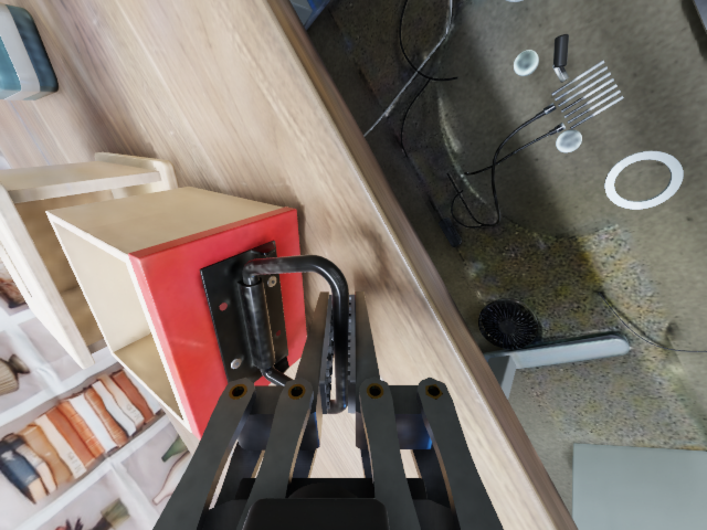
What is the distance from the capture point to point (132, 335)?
231 mm

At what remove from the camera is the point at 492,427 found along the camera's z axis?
0.556ft

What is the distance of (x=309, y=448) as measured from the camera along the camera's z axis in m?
0.113

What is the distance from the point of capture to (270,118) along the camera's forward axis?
0.178 meters

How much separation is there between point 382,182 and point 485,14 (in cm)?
91.5

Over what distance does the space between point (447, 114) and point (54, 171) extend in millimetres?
934

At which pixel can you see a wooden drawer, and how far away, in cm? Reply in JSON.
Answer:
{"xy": [200, 278], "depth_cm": 14.1}

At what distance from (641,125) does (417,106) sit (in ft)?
1.850

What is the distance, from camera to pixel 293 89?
0.161 metres

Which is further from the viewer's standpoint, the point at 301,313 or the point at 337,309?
the point at 301,313

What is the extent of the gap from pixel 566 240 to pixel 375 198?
3.029 ft

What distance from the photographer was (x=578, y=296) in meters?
0.895

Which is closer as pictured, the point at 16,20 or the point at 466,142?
the point at 16,20

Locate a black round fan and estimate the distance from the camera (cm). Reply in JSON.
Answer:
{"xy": [510, 311], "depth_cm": 95.7}

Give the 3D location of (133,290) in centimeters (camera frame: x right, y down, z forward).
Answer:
(-16.6, 2.0, 22.4)

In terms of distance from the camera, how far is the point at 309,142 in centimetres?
16.8

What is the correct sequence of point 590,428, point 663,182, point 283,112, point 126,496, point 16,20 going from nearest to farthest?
point 283,112
point 16,20
point 126,496
point 663,182
point 590,428

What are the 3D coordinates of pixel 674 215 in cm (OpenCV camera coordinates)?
(77.2, -11.8, 71.7)

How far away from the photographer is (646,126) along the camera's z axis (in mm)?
688
